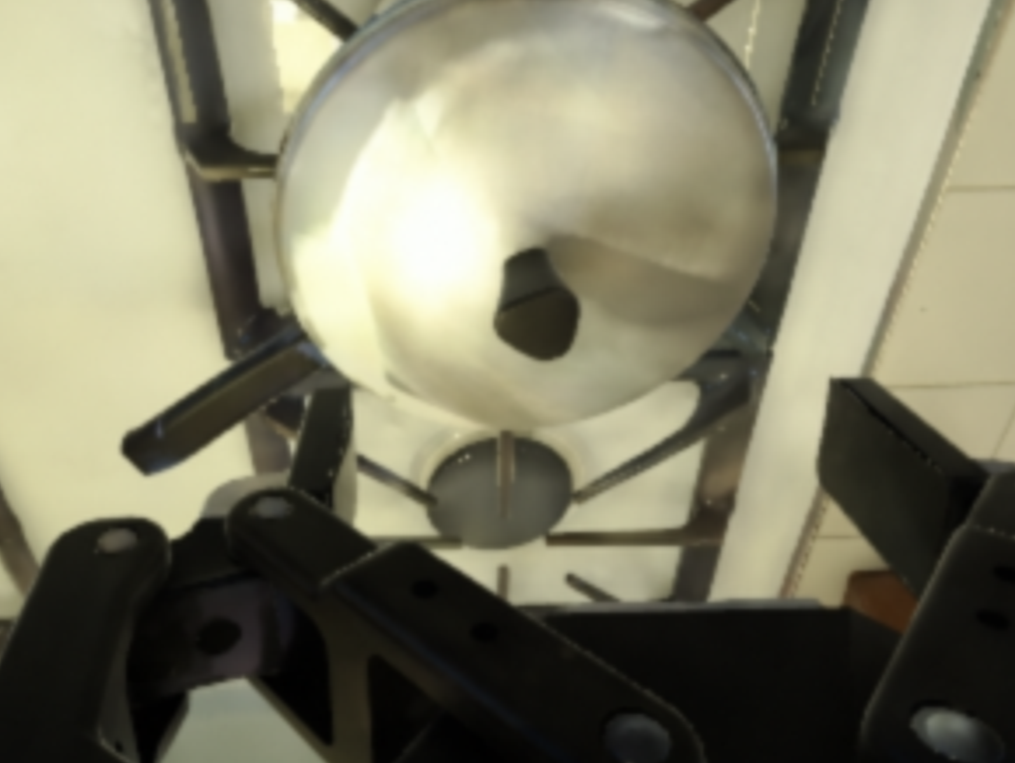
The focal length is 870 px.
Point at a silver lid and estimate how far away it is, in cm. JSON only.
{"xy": [586, 232], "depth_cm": 26.2}
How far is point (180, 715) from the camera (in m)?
0.111
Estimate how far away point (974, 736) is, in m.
0.070
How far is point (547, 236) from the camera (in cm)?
26.1
